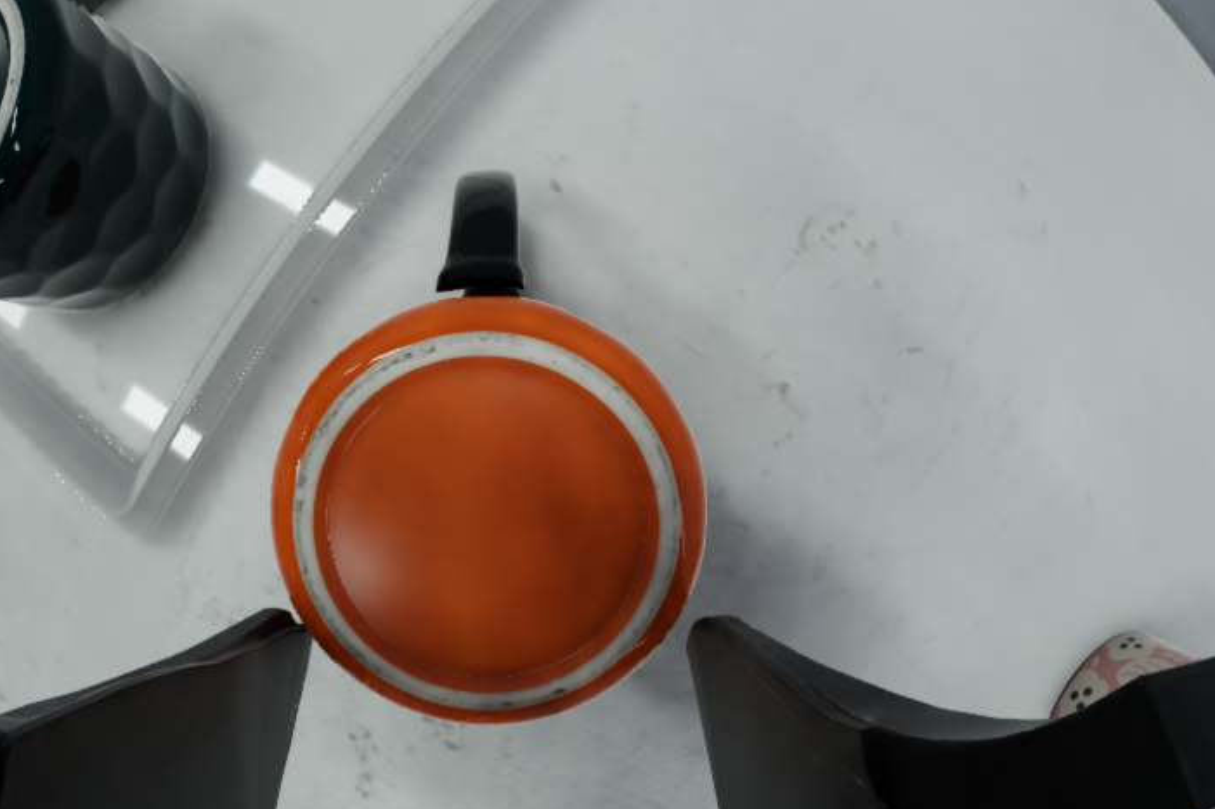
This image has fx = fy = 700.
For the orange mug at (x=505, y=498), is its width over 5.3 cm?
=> Yep
